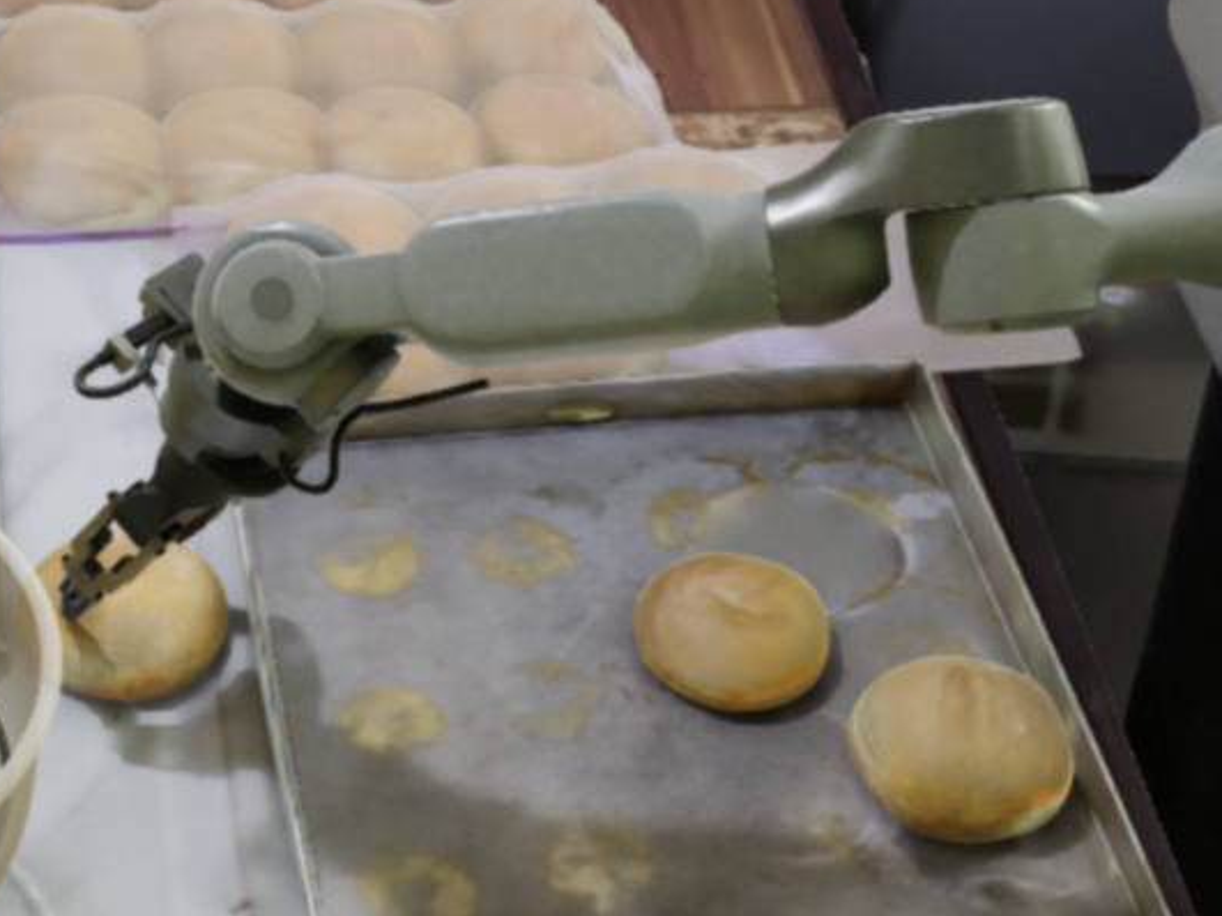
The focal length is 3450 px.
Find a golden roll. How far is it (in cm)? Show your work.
Pixel: (728, 631)
Opposite edges: (635, 631), (828, 631)
Size in pixels = 828 − 635 = 193 px
True size ≈ 11.0 cm
Distance = focal length × true size ÷ size in pixels = 3450 × 11.0 ÷ 193 = 196.6 cm
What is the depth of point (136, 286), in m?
2.25
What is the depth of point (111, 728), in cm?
192.5
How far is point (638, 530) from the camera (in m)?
2.08
